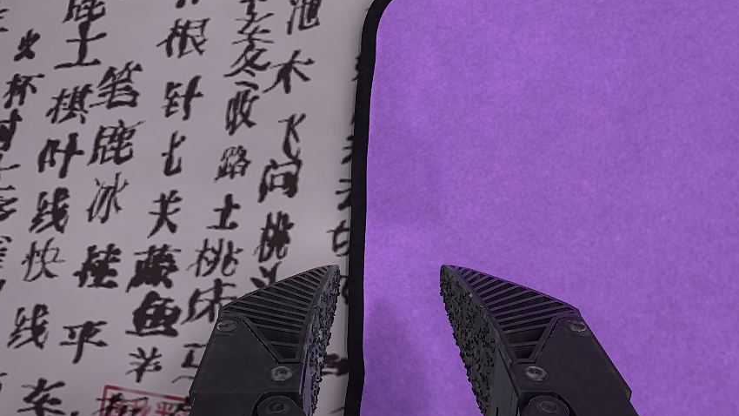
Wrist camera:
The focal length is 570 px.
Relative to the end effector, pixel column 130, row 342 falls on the left.
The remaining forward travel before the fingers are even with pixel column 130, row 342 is four centimetres.
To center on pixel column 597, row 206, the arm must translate right.
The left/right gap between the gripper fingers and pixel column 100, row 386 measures thirteen centimetres left.
